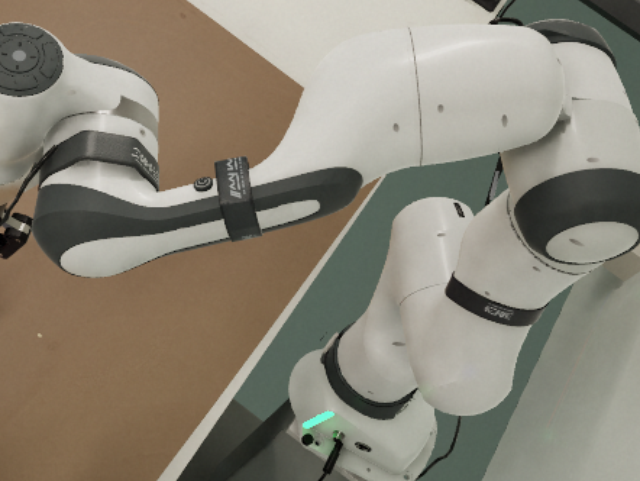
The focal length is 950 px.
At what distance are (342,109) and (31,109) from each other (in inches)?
9.26

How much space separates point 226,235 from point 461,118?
198 mm

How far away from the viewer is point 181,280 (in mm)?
1263

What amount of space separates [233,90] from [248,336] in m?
0.403

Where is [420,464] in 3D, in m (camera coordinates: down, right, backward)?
(0.311, 0.136, -1.389)

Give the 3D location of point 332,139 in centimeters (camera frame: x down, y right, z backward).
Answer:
(-7.6, 0.8, -72.4)

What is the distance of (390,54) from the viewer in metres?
0.734

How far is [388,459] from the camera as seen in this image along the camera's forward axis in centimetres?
133.7

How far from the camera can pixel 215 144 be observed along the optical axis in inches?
54.59

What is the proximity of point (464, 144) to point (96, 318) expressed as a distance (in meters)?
0.614

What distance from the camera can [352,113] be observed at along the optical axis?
725 millimetres

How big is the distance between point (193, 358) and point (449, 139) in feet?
1.919

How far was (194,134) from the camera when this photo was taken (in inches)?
54.37

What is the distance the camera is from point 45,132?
74.7 cm

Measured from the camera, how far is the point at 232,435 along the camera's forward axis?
1976 millimetres

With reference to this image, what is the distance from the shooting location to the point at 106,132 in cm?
72.4

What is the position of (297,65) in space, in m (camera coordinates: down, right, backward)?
(-0.278, -0.037, -1.522)
